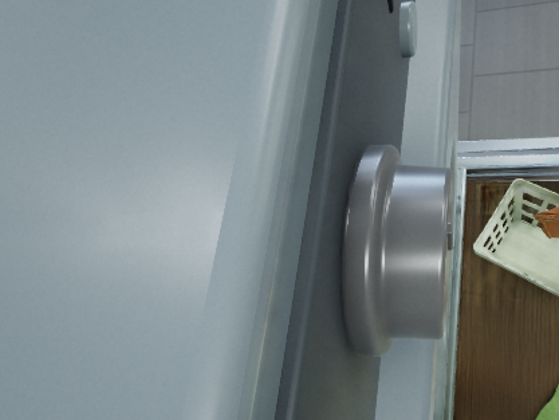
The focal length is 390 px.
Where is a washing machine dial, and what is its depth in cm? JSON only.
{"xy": [400, 267], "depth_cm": 7.4}
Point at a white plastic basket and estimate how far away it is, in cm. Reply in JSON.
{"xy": [542, 263], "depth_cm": 47.3}
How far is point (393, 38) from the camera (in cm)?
11.3
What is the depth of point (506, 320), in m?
0.470
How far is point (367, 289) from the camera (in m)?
0.072
